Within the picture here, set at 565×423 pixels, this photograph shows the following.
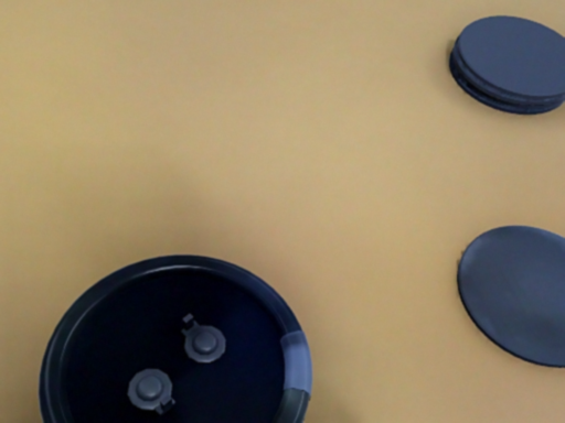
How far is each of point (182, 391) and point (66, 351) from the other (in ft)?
0.057

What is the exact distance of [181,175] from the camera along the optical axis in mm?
179

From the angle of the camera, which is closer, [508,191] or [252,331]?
[252,331]

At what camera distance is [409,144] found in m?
0.193

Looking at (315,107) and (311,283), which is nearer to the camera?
(311,283)

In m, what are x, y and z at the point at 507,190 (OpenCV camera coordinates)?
(0.064, -0.006, 0.185)

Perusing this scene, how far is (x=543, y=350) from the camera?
15.2 centimetres

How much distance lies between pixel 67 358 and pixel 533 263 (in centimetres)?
12.1

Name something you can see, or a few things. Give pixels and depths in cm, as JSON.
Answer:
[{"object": "dark blue disc", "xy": [481, 47], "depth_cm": 21.1}]

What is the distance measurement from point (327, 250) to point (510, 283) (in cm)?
4.6

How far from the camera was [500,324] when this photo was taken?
0.155 m

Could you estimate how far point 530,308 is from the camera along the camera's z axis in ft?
0.521

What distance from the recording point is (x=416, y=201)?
0.180 m

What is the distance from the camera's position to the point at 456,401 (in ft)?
0.475

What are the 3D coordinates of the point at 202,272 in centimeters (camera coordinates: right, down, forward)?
(-1.2, 1.0, 10.2)

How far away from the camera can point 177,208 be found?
0.563 ft

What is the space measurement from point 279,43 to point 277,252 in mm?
85

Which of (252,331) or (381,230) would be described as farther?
(381,230)
